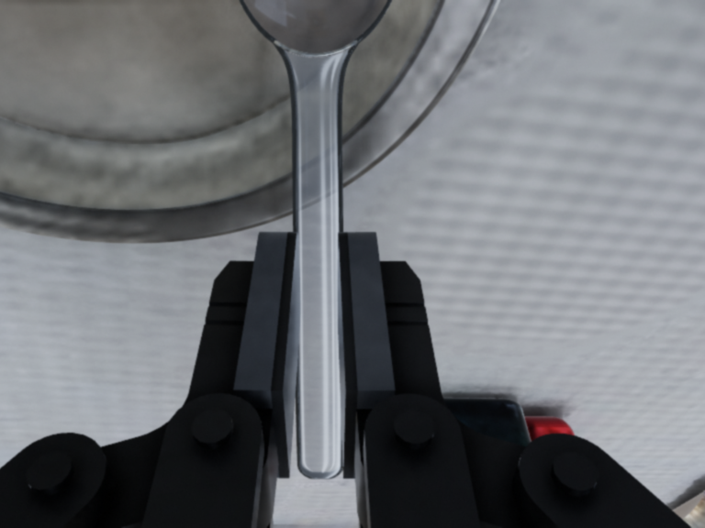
camera-to-point at (x=57, y=43) minus camera-to-point at (x=246, y=526) (m)? Use a full sentence. Behind the point at (x=246, y=526), at a greater camera distance, sits the point at (x=57, y=43), by 0.049 m.
Camera-wise, the point at (x=355, y=45) or the point at (x=250, y=450), which is closer? Use a full sentence. Depth-wise, of the point at (x=355, y=45) and the point at (x=250, y=450), the nearer is the point at (x=250, y=450).
What's the z-distance of the point at (x=469, y=462) from the camera (m)? Use a full sentence. The point at (x=469, y=462) sits 0.081 m from the camera.
Checking: how far is the point at (x=277, y=153) from my camera right now (m)? Use a full sentence. The distance between the lens and the point at (x=277, y=153) is 0.131 m.
quick q: the point at (x=50, y=109) under 0.08 m from the cam? no
What distance is there between the point at (x=469, y=462) and the point at (x=57, y=43) (m)? Use a full sentence. Taking depth into account, the point at (x=469, y=462) and the point at (x=57, y=43) are 0.104 m apart.
